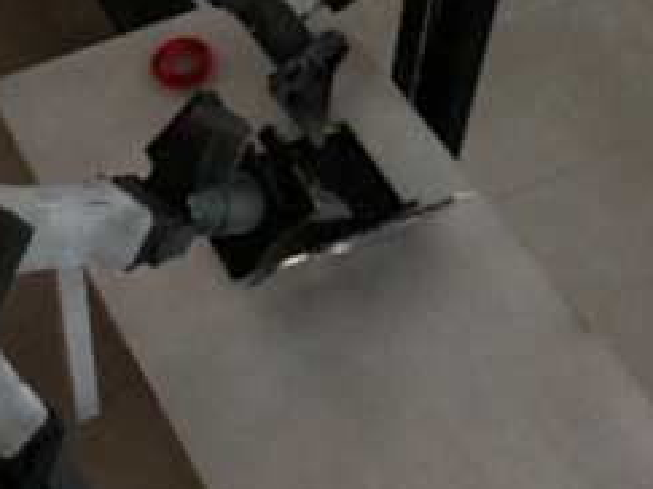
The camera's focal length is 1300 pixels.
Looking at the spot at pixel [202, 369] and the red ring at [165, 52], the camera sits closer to the spot at pixel [202, 369].
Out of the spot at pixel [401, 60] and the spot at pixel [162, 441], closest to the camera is the spot at pixel [401, 60].
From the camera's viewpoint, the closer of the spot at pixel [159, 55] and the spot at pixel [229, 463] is the spot at pixel [229, 463].
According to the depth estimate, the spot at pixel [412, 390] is 1.35 meters from the camera.
